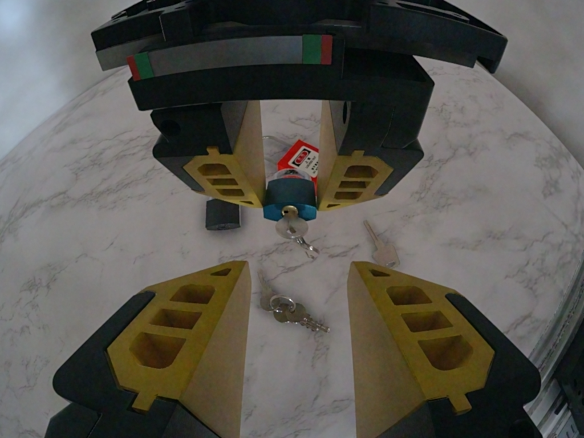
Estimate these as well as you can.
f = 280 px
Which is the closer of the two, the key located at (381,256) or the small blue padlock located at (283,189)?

the small blue padlock

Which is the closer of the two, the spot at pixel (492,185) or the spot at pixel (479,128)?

the spot at pixel (492,185)

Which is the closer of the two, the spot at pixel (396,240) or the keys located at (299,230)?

the keys located at (299,230)

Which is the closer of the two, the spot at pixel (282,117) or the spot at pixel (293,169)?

the spot at pixel (293,169)

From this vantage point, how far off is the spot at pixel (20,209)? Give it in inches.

10.6 inches

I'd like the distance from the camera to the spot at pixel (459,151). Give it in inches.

11.4 inches

